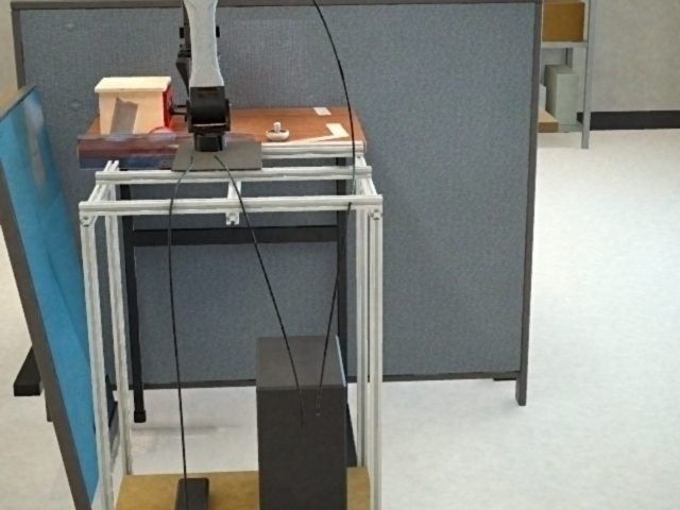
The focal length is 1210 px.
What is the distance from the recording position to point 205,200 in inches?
79.19

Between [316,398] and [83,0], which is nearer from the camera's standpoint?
[316,398]

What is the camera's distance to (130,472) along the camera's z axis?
2.468 metres

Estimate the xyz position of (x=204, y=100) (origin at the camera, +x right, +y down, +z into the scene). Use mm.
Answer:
(-259, -295, 2315)

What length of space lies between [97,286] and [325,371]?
44.7cm

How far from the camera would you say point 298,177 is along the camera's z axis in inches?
87.10

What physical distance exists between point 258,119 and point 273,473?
0.914 meters

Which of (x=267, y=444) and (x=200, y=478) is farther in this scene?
(x=200, y=478)

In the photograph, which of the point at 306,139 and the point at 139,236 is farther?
the point at 139,236

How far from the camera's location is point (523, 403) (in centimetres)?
317.1

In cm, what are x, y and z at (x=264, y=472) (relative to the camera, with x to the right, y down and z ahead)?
(-13.7, 39.2, 218.8)

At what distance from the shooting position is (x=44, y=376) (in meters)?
2.533

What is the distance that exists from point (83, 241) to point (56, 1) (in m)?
0.990

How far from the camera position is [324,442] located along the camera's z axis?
2.178 meters

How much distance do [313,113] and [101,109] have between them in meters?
0.511

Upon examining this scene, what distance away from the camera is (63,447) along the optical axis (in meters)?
2.584

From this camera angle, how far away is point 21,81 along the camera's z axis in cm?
283.8

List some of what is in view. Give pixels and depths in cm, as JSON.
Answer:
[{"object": "drawer box", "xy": [138, 91], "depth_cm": 258.0}]
